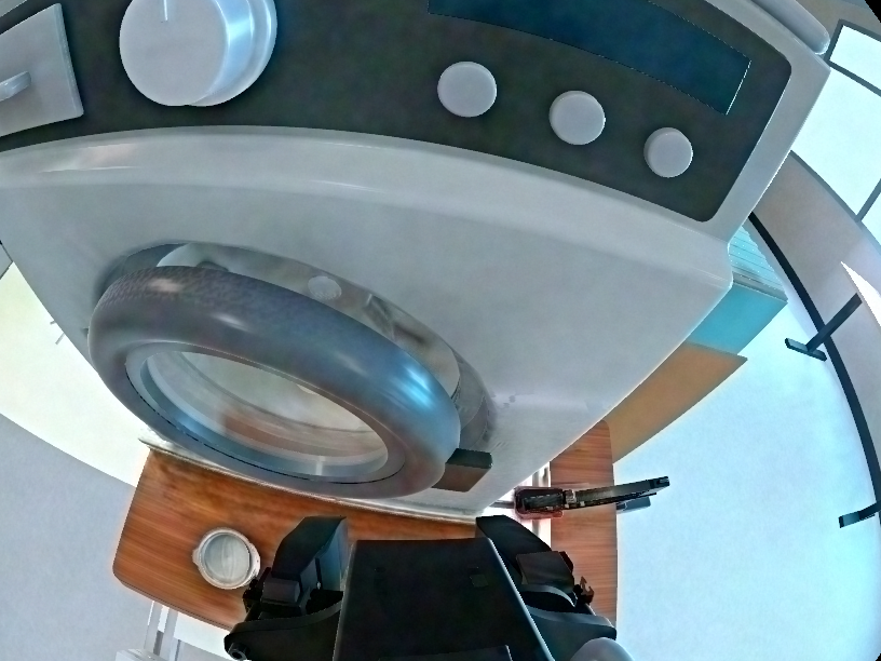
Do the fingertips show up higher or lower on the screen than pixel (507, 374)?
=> Lower.
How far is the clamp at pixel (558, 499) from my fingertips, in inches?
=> 11.6 inches.
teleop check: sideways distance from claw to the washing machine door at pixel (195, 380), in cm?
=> Left: 13.0 centimeters.
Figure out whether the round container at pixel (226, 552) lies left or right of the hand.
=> Left.
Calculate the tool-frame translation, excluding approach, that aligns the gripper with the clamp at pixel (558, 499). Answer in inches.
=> Right: 6.1 inches, then down: 4.3 inches.
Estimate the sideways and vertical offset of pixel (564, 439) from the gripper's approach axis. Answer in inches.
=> Right: 3.6 inches, then up: 0.4 inches.
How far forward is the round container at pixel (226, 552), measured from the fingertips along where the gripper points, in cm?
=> 18.6 centimeters.
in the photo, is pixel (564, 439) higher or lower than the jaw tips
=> Higher.
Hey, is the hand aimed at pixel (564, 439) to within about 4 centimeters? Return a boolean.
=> False
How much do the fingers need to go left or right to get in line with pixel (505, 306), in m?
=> Right: 0.035 meters.
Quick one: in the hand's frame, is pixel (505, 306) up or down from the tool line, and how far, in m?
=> Up: 0.088 meters.
